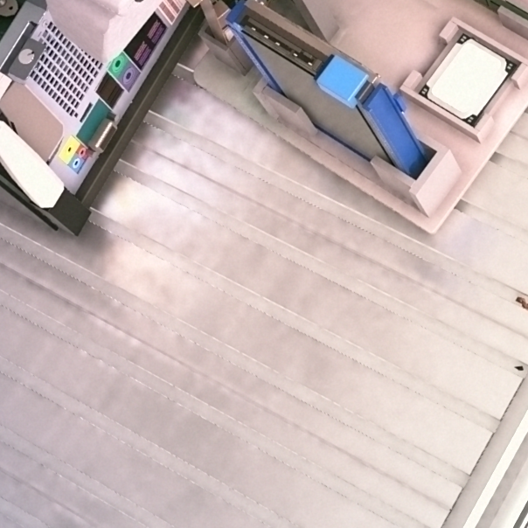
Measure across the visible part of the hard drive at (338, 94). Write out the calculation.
Real size ≈ 14.8 cm
Edges: (227, 24), (423, 149)
Size in pixels = √((423 − 227)² + (149 − 24)²) = 232 px
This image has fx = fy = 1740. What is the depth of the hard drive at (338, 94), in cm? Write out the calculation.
Distance = focal length × real size ÷ size in pixels = 1740 × 14.8 ÷ 232 = 111.0 cm
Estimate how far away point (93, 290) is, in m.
1.196
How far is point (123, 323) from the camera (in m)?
1.183
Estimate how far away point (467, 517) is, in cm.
108.8
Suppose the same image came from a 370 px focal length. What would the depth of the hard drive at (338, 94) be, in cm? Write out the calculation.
Distance = focal length × real size ÷ size in pixels = 370 × 14.8 ÷ 232 = 23.6 cm
